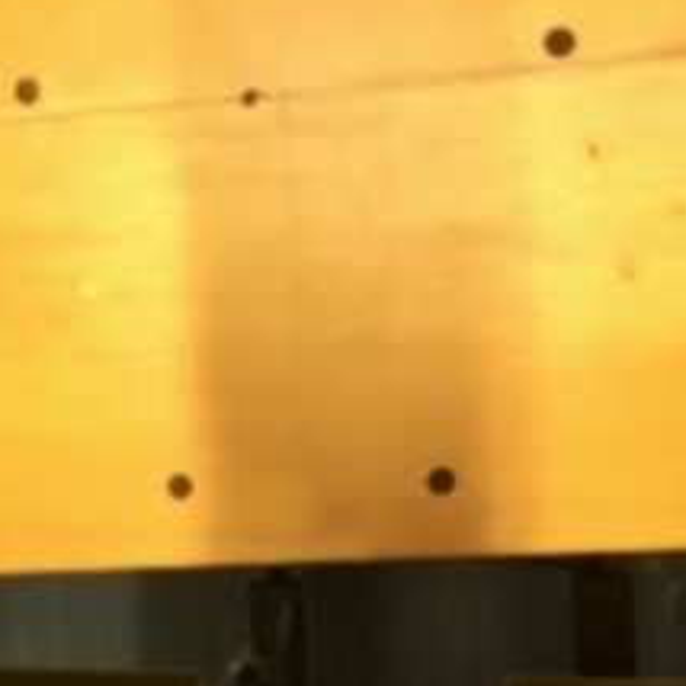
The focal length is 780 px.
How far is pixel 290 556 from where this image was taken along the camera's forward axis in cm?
24.1

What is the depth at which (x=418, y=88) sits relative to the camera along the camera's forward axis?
0.776ft

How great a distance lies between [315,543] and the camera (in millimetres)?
241

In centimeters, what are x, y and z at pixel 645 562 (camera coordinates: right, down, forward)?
(40.7, 30.3, 110.5)

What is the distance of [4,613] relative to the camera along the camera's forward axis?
1118 mm

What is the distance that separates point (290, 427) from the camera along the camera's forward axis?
0.788 ft

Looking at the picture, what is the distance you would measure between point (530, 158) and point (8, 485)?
190 millimetres

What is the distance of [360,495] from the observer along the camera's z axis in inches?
9.47

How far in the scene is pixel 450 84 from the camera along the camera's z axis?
236 mm

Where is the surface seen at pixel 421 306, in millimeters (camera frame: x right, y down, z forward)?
(22, -11, 238)

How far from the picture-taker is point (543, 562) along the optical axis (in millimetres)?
1107

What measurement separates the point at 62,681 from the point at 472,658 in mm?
1165

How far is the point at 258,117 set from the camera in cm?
23.7

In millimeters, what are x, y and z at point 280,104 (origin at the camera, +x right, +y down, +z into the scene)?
(-20, -71, 237)
